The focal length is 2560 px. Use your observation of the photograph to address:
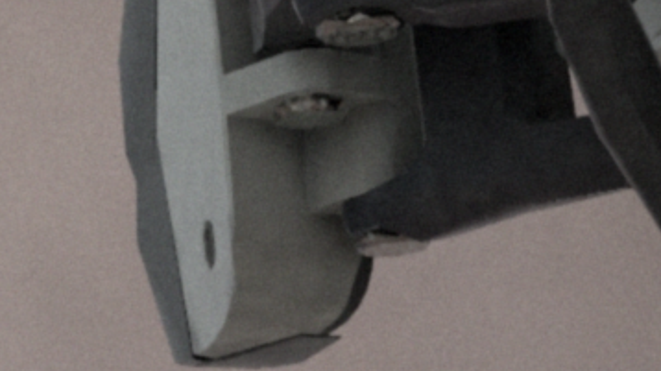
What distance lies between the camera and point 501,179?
0.240 metres

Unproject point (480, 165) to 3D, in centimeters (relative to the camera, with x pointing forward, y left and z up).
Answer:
(24.1, -1.4, 0.2)

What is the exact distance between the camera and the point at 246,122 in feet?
0.836

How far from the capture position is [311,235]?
25.9 cm

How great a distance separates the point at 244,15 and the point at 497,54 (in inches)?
1.18

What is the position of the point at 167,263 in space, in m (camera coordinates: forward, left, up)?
(0.286, 0.018, -0.009)

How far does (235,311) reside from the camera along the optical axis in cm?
25.7

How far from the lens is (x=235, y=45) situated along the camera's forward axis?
0.840 ft

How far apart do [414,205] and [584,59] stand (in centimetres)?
6.6

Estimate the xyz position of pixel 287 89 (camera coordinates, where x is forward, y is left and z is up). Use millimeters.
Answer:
(248, 4, 9)

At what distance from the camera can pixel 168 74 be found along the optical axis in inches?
11.03

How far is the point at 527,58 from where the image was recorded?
0.242 metres

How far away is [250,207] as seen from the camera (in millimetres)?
254

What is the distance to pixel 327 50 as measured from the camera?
0.817ft
